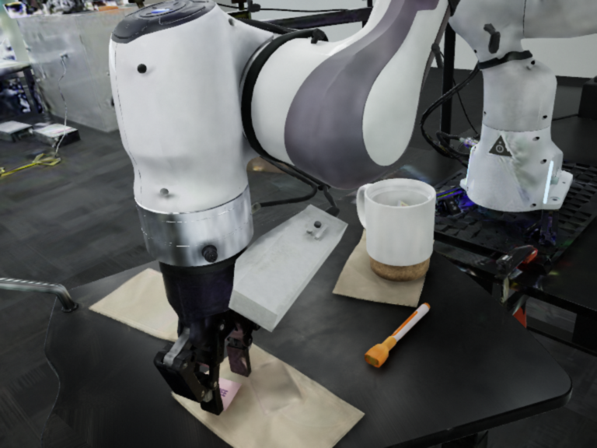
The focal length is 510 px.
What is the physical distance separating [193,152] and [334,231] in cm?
14.3

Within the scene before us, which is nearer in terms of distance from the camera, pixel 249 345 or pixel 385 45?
pixel 385 45

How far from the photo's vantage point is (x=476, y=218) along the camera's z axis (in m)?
0.951

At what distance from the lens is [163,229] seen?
0.373 metres

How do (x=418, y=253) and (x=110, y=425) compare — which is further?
(x=418, y=253)

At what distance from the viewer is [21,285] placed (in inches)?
24.76

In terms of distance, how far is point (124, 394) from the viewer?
0.534m

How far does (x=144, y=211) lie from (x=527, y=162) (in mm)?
703

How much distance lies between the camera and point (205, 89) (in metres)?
0.331

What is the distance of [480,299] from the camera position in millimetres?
626

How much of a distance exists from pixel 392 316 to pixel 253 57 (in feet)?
1.182

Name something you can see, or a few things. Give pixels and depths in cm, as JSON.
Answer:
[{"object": "white mug", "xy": [405, 257], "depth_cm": 64.0}, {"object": "orange marker", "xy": [416, 316], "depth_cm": 59.2}, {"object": "beige paper", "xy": [351, 280], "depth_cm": 67.2}]

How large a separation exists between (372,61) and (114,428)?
41.3 centimetres

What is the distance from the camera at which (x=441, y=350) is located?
55.4cm

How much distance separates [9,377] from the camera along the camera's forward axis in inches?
80.22

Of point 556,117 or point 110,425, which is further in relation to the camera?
point 556,117

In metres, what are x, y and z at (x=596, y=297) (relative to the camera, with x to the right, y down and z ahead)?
(0.425, 0.105, 0.730)

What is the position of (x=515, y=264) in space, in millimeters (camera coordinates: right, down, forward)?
(333, 61, 784)
